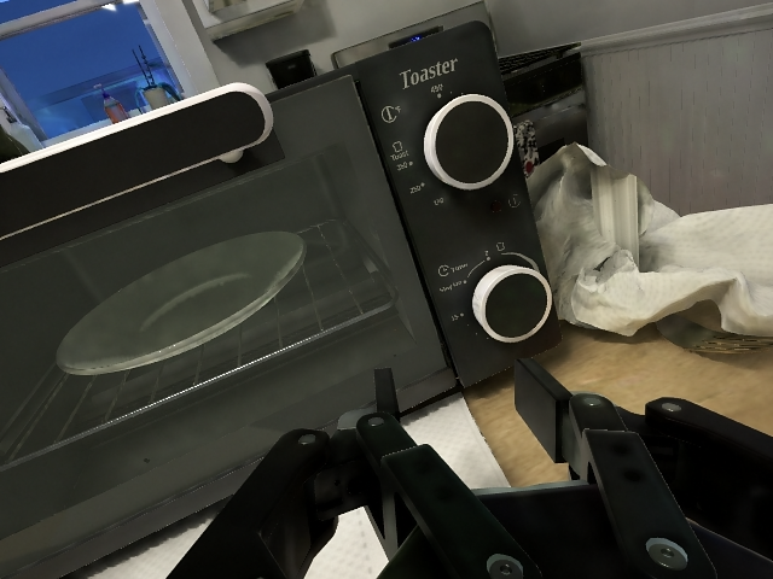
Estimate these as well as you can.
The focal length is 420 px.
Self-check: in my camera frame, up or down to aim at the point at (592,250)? up
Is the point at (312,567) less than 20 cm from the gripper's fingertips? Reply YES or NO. YES
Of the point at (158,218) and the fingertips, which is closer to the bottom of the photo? the fingertips
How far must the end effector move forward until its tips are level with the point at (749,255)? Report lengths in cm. 9.8
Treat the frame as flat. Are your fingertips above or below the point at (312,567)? above
